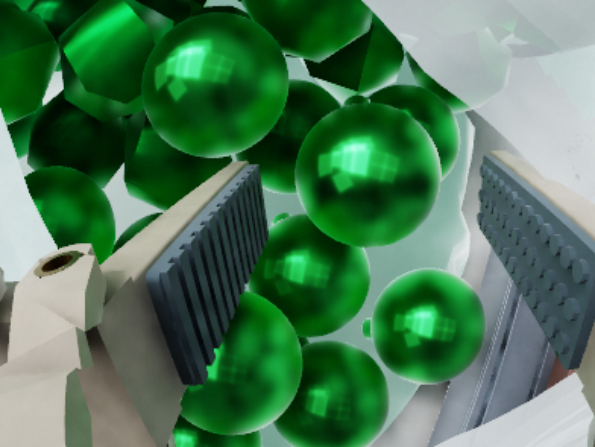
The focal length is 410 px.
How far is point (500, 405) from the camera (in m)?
0.13
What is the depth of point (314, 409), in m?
0.11
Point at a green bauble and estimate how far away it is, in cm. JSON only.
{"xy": [387, 189], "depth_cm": 8.9}
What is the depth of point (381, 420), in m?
0.12
